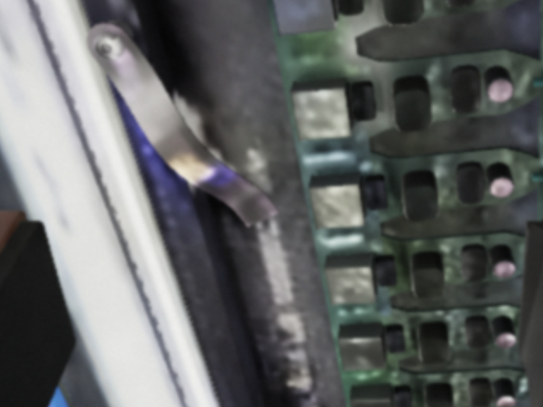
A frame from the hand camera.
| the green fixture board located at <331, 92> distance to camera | 17 cm |
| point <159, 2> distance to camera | 18 cm |
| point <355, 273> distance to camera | 21 cm |
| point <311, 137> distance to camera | 18 cm |
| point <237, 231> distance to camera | 21 cm |
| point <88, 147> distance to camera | 20 cm |
